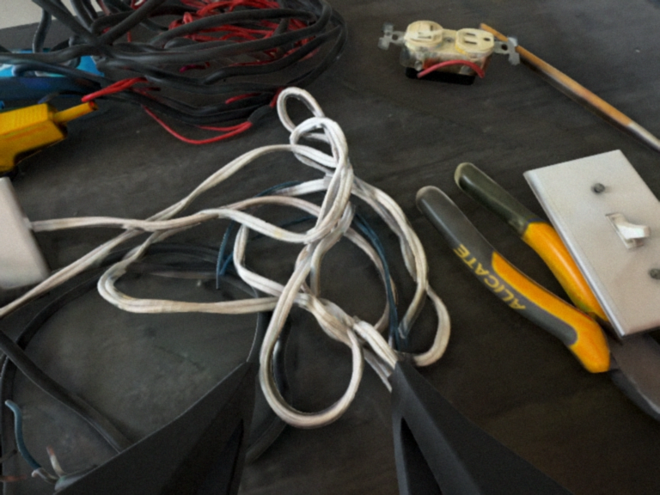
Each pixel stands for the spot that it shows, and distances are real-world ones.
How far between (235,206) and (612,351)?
23.9cm

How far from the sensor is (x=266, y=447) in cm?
20.6

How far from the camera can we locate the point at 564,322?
0.714ft

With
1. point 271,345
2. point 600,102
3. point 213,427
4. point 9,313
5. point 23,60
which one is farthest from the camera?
point 600,102

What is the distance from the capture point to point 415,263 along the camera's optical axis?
250mm

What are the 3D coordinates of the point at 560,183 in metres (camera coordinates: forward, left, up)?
(0.249, -0.149, 0.041)

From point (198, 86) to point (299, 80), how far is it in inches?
3.30

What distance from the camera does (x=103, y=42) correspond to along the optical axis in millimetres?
270

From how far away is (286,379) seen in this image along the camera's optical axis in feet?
0.691

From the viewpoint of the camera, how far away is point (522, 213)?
25.0 centimetres

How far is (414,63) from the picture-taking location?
306mm

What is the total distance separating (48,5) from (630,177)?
392 millimetres

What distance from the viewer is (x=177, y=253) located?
0.259 metres

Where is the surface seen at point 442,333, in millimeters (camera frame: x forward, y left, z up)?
(225, -65, -50)

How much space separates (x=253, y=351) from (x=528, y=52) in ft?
1.077

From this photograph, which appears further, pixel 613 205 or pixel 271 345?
pixel 613 205

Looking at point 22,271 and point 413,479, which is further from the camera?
point 22,271
